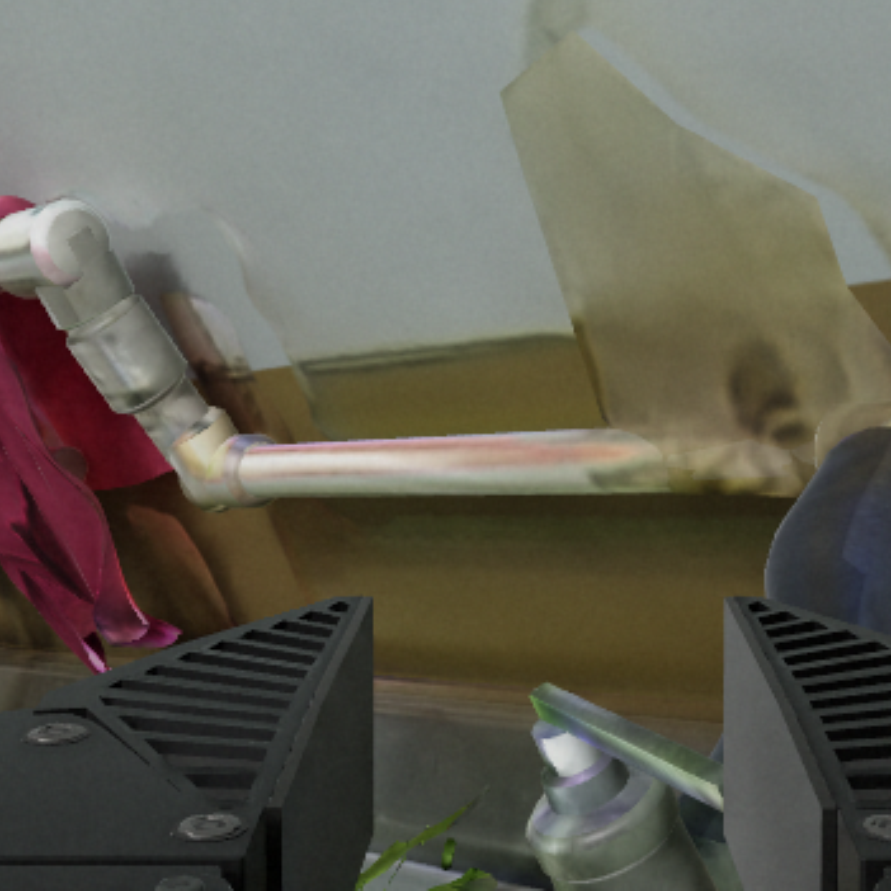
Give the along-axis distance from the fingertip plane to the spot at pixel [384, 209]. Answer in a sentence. It's 36 cm.
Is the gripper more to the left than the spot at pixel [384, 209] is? No.
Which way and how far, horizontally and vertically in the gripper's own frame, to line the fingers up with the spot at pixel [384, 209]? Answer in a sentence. Move the gripper 5 cm to the left and 6 cm up.
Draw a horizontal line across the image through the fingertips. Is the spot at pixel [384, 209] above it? Yes.
